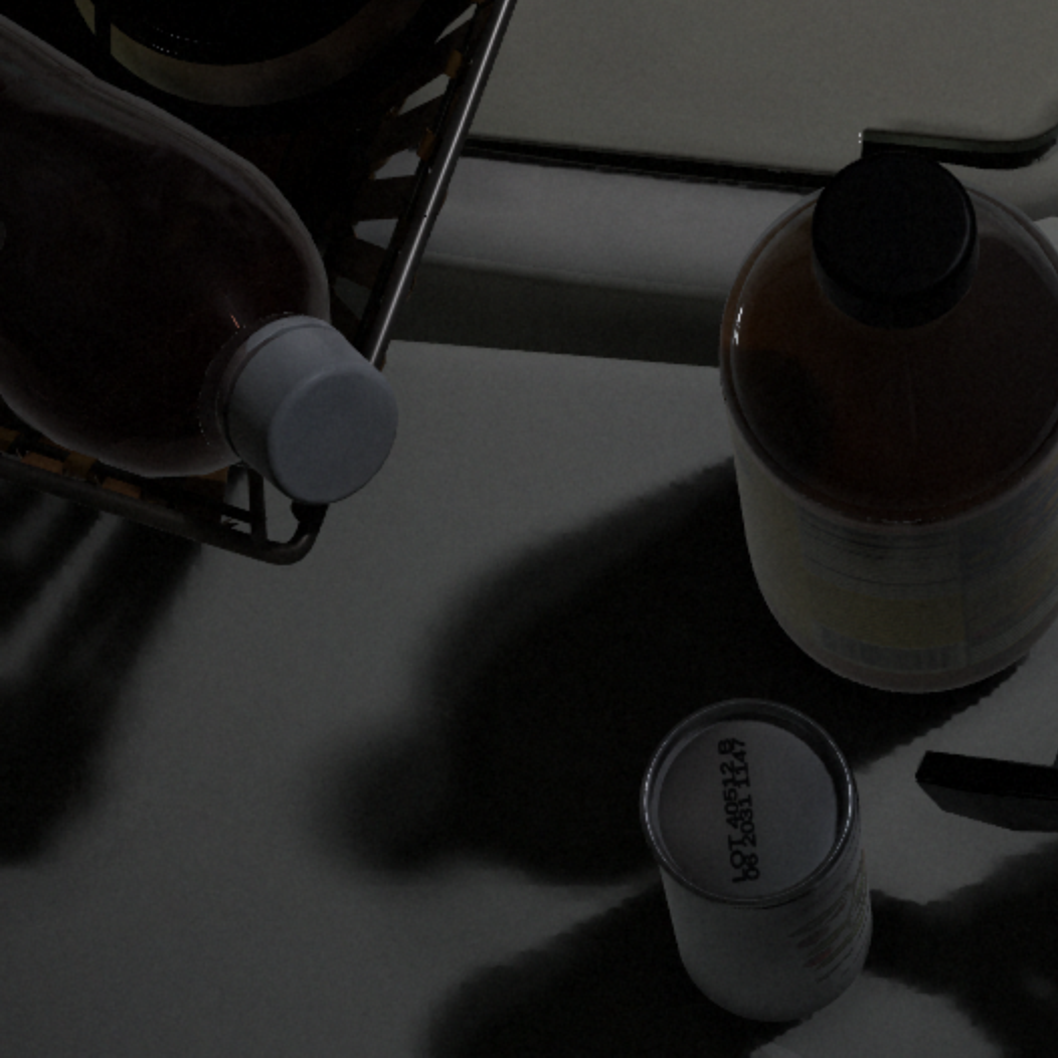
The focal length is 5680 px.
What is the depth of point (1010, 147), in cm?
121.9
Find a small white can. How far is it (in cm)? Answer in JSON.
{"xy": [751, 825], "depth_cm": 108.8}
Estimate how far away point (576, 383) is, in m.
1.210
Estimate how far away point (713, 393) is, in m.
1.207
